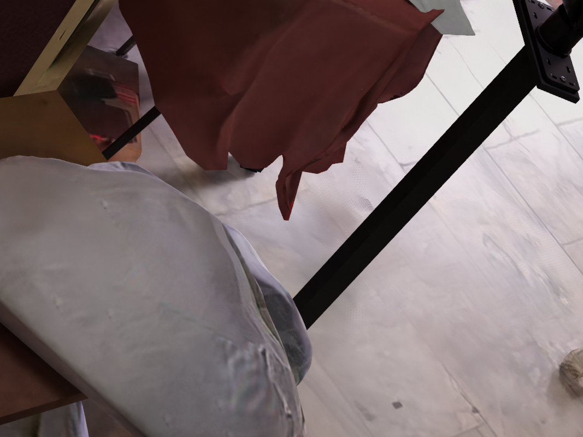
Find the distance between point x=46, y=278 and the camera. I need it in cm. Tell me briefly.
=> Somewhere near 274 cm.
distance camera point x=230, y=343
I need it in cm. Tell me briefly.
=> Depth: 286 cm.
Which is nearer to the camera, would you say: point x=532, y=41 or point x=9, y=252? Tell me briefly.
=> That would be point x=9, y=252.
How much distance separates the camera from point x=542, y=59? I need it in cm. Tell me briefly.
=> The camera is 340 cm from point x=542, y=59.
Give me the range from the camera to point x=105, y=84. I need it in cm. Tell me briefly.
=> Maybe 405 cm.
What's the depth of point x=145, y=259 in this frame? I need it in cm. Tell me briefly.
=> 285 cm, roughly.
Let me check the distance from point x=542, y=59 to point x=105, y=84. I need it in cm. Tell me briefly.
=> Around 100 cm.
